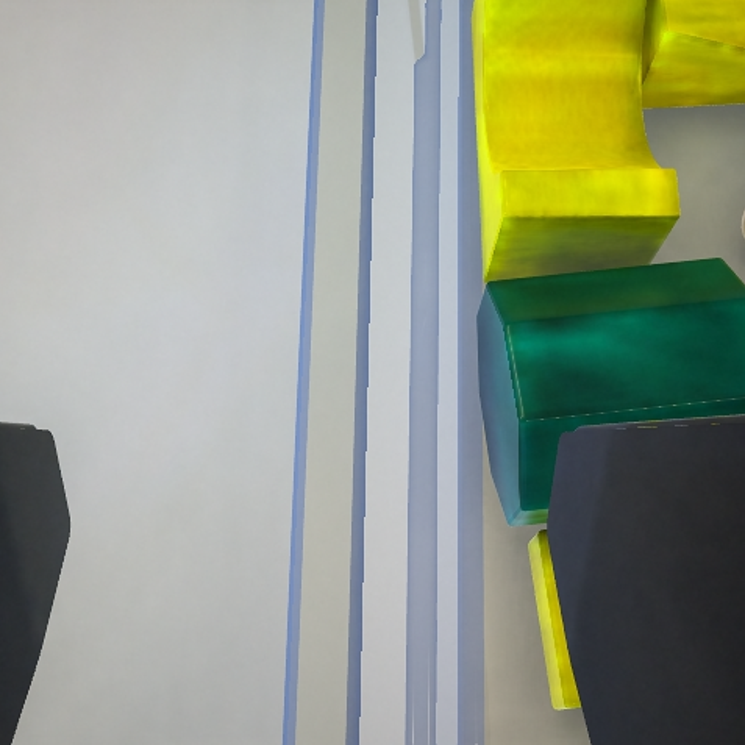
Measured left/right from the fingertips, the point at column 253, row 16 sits 1.6 centimeters left.
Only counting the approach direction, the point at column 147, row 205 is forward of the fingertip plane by 13.2 centimeters.
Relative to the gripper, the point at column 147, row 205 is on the left.
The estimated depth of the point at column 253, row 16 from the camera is 24.8 centimeters.
